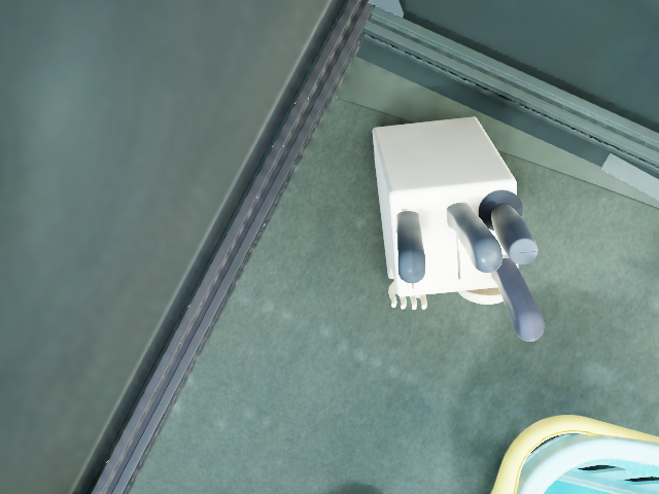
Prompt: What's the length of the vector from the toy knife @ (411, 272) to the toy sharpening steel @ (498, 204)? No need to be exact. Don't use digits.
Response: Seven centimetres.

Prompt: Tell me the distance from the camera to the surface at (91, 221). No need to be exact. Don't use digits.
Response: Thirty-two centimetres.

Prompt: How far away does the toy sharpening steel @ (498, 204) sit from the point where this was shot? No need to be exact. Don't use digits.
Response: Thirty-eight centimetres.

Prompt: At what distance from the camera does the surface at (550, 340) appear? No need to be exact. Don't use digits.
Response: Fifty centimetres.

Prompt: Looking at this photo, what's the depth of the toy knife @ (411, 272)? No need to be exact. Don't use digits.
Response: Thirty-five centimetres.

